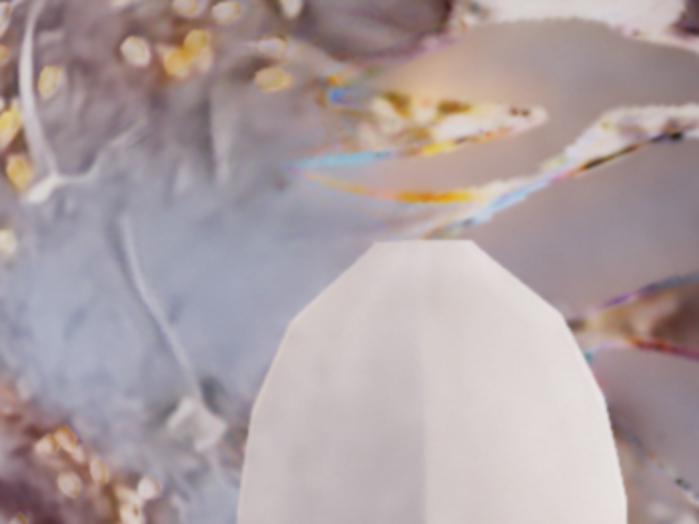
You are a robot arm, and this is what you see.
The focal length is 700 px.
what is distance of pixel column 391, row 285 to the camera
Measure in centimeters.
6.2 centimeters
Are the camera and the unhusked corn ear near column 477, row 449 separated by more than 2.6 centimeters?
Yes
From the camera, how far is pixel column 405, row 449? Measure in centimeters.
5.3 centimeters
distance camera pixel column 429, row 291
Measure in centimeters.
6.1 centimeters
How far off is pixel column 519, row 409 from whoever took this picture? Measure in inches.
2.1 inches
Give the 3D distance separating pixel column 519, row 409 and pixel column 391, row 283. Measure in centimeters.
1.6 centimeters
